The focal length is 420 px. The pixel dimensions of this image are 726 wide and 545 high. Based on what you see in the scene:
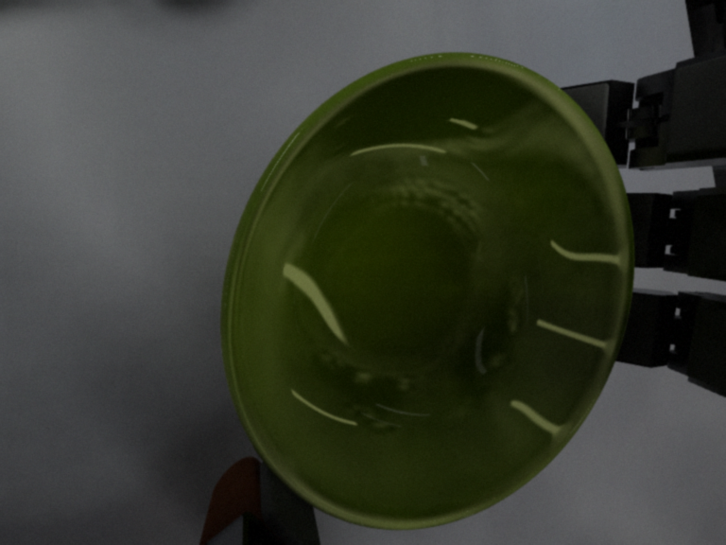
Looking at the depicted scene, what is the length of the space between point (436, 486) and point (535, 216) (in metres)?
0.112

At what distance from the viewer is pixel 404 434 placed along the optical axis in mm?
165

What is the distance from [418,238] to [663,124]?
0.092 m

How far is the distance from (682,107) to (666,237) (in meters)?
0.054

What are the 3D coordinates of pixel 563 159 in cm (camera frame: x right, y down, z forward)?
(7.2, -4.1, 15.1)

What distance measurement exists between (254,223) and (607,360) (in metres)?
0.143

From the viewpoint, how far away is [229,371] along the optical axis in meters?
0.105

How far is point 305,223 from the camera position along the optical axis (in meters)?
0.143

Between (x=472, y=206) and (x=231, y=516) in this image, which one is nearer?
(x=231, y=516)

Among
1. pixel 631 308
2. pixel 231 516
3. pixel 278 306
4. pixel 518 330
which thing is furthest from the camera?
pixel 518 330

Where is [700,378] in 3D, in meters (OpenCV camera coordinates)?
(0.118, 0.037, 0.146)

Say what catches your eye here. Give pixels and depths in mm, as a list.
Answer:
- green bowl [360, 378]: 166 mm

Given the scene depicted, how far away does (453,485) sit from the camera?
15.3 centimetres

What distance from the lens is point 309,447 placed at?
0.133m

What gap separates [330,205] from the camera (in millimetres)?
148

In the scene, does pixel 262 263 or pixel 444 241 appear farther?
pixel 444 241

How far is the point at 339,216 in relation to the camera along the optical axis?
6.00 inches

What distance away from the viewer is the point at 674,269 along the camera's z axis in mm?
162
